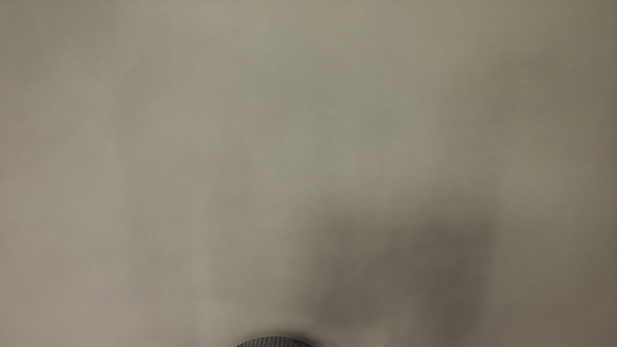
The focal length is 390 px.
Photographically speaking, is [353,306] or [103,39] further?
[353,306]

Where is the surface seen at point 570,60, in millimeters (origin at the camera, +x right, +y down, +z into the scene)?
(81, -35, 122)

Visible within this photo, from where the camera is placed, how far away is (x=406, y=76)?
12.3 centimetres

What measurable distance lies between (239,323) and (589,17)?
6.09 inches

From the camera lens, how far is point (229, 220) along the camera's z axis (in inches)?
5.37

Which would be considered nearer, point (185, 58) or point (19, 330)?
point (185, 58)

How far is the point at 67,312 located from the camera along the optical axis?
5.79 inches

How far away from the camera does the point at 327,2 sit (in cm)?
11.6

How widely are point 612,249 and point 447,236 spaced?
6.0cm

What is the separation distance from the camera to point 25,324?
0.148 metres

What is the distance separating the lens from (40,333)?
0.490 ft

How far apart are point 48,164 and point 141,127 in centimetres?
3.4

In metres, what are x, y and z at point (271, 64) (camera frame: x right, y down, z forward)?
(-0.011, -0.034, 0.121)

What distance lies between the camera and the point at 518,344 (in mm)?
153

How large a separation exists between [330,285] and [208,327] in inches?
1.94

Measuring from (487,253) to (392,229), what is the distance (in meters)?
0.036

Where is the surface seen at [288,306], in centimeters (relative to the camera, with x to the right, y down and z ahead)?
(-0.7, 5.0, 14.7)

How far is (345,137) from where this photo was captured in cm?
12.8

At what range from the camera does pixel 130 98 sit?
12.4cm

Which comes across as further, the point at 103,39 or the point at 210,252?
the point at 210,252

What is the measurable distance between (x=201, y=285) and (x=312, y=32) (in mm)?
97
